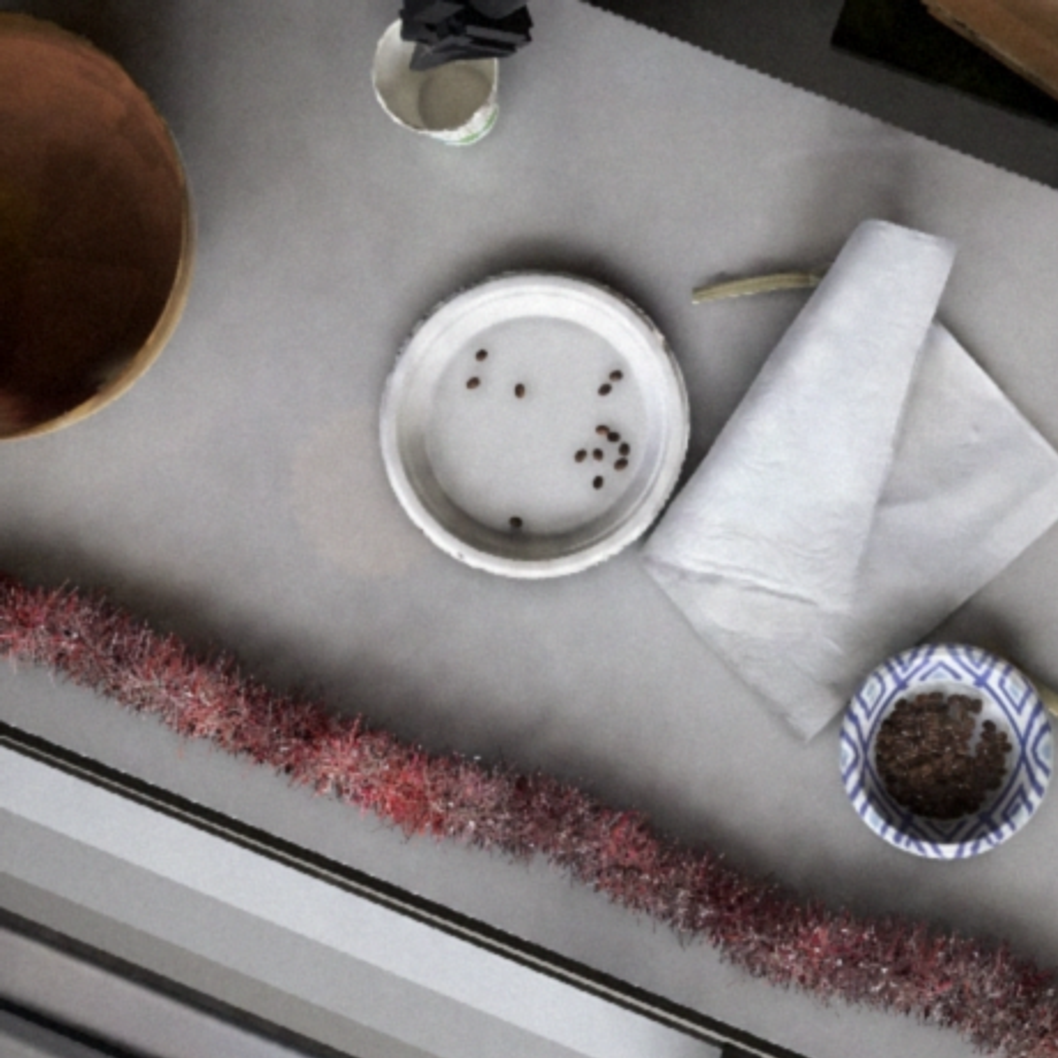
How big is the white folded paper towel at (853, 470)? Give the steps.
Real size ≈ 27.8 cm
Opposite edges: (692, 623), (971, 359)
Size in the image = √((971 - 692)² + (623 - 359)²) = 384 px
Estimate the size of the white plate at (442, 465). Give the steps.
Real size ≈ 22.3 cm
Opposite edges: (424, 533), (643, 314)
Size in the image = √((643 - 424)² + (533 - 314)²) = 310 px
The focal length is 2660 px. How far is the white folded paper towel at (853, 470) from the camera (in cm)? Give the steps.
Distance = focal length · real size / size in the image = 2660 · 27.8 / 384 = 192.6 cm
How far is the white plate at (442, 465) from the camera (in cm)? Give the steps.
Distance = focal length · real size / size in the image = 2660 · 22.3 / 310 = 191.3 cm
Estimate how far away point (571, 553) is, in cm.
191.3
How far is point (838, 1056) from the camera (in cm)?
191.0
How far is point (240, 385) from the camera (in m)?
1.95
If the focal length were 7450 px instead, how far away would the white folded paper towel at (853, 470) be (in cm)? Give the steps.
Distance = focal length · real size / size in the image = 7450 · 27.8 / 384 = 539.3 cm
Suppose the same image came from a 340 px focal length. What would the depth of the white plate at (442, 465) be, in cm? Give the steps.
Distance = focal length · real size / size in the image = 340 · 22.3 / 310 = 24.5 cm
